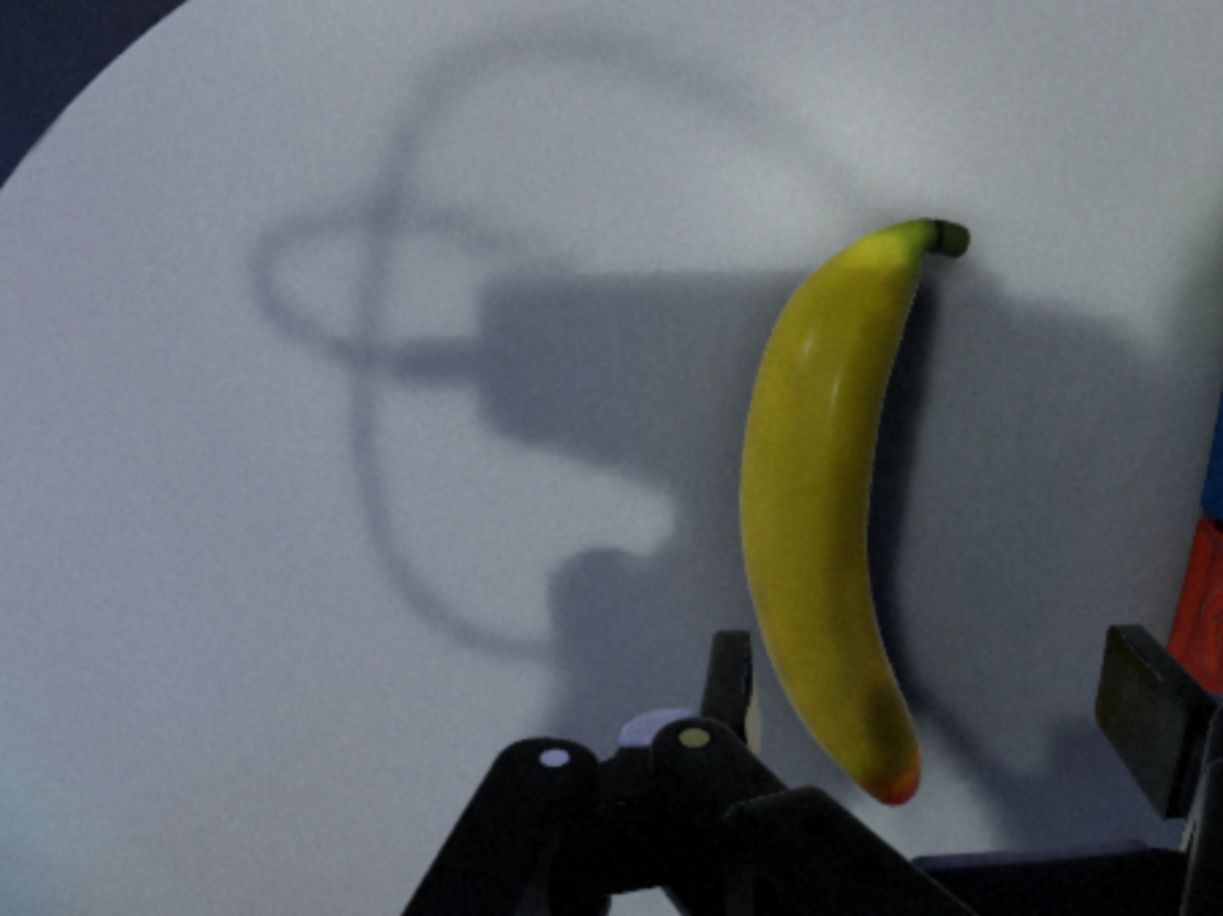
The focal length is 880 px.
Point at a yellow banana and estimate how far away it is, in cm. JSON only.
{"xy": [811, 523], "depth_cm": 22.5}
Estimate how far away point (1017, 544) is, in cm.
26.5
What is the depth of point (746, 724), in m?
0.125
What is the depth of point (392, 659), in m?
0.280
